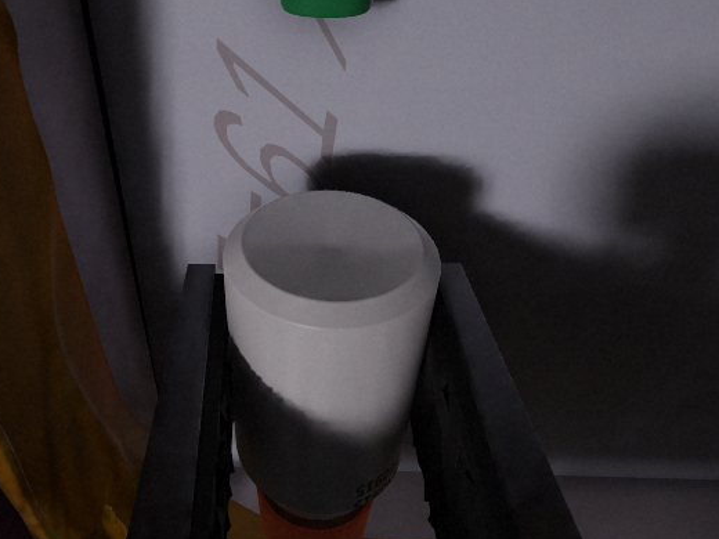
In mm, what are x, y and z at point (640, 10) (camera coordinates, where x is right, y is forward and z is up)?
(39, 91, 37)

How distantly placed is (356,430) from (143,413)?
0.223ft

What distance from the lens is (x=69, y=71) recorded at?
0.08m

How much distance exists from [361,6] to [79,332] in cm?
6.7

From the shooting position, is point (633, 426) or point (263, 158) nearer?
point (263, 158)

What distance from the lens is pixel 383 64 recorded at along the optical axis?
0.302 ft

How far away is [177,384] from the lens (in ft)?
0.23

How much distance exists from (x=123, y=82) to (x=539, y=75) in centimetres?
6.4

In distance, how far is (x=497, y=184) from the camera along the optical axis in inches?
4.26

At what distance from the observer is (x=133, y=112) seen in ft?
0.30

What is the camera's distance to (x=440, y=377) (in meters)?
0.08

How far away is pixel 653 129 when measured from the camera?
0.10 meters

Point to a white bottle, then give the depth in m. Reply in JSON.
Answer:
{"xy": [311, 369], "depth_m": 0.072}

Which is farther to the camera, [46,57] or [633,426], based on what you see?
[633,426]

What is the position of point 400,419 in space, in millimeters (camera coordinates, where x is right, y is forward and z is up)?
(5, 87, -20)

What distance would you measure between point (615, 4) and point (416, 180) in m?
0.04

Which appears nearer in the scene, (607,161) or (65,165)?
(65,165)

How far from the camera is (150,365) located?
0.424ft
